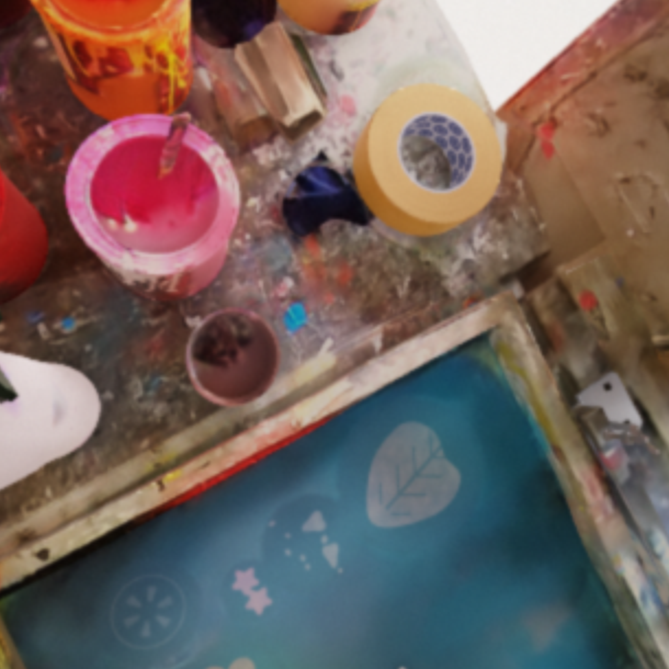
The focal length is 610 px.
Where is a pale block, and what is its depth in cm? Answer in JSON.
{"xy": [303, 110], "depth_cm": 57.2}
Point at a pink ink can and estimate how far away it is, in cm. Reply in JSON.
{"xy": [119, 194], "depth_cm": 44.4}
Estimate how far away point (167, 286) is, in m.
0.478
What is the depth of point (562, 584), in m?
0.615
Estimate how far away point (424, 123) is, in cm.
60.2
